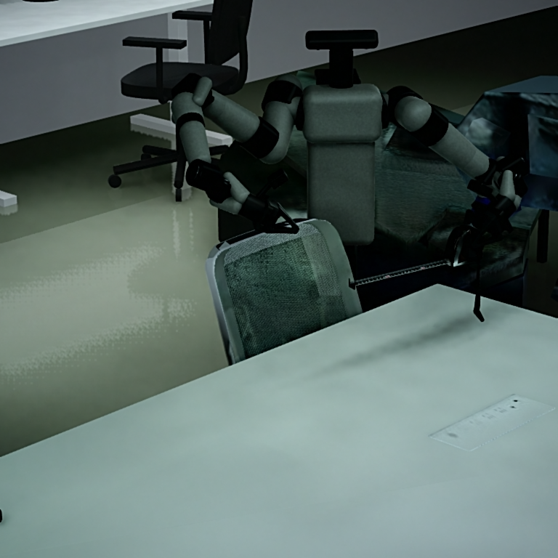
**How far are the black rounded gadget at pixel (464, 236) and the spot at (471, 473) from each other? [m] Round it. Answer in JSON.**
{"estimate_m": 0.7}

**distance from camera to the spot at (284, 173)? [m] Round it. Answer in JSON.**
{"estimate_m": 4.1}

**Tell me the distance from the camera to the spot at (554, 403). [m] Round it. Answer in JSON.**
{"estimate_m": 3.9}

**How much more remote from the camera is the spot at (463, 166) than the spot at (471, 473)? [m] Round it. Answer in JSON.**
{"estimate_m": 0.9}

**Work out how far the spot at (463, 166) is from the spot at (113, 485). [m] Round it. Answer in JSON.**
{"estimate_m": 1.4}

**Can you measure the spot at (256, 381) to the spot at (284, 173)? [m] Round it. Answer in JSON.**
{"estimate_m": 0.5}

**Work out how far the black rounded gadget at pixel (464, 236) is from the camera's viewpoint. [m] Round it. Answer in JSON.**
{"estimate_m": 4.1}

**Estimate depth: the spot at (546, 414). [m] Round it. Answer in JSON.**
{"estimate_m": 3.9}

